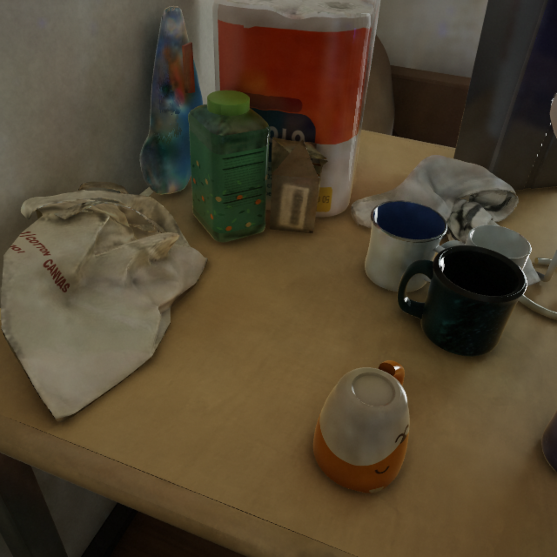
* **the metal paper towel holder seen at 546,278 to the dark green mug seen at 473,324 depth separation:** 0.14 m
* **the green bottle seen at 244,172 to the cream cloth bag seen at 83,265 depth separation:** 0.12 m
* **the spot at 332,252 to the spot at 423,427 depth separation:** 0.23 m
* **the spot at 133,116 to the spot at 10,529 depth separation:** 0.14 m
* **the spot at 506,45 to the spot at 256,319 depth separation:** 0.17 m
